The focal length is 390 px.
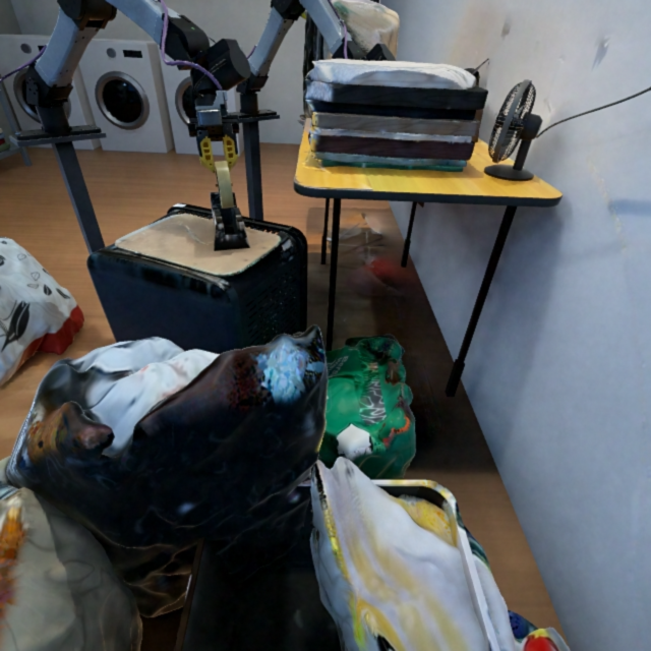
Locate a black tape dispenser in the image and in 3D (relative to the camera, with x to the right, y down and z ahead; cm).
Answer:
[230, 238], at (-20.4, -18.7, 84.0)

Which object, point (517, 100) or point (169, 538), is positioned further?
point (517, 100)

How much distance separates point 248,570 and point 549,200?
95.9 centimetres

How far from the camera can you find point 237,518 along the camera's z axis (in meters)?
0.62

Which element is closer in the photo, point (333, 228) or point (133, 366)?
point (133, 366)

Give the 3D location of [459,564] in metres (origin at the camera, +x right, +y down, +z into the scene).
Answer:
(0.207, 0.369, 0.604)

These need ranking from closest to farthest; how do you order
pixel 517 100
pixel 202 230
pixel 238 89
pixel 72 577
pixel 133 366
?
1. pixel 72 577
2. pixel 133 366
3. pixel 517 100
4. pixel 202 230
5. pixel 238 89

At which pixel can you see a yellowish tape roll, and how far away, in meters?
(227, 187), 0.778 meters

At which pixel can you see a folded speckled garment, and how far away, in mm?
(475,123), 853 mm

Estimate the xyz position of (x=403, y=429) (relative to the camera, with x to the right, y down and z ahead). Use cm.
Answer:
(16.1, 21.6, 80.7)

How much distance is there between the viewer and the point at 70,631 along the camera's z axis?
0.46m

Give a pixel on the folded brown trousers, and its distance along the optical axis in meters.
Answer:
(391, 149), 0.884 meters

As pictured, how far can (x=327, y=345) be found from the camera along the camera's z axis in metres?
1.16

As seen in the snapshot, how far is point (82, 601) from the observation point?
478mm

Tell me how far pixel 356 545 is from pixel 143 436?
387 mm

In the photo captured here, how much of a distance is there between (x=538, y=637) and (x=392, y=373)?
1.710 ft

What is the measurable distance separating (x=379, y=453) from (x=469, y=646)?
34.8 centimetres

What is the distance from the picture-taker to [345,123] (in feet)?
2.78

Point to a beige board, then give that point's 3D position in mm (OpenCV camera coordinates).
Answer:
(166, 241), at (-356, -188, 874)

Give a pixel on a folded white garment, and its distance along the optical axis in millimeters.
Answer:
(423, 74), 786 millimeters

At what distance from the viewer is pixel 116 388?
1.663 ft

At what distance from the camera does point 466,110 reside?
850mm

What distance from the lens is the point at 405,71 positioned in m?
0.78
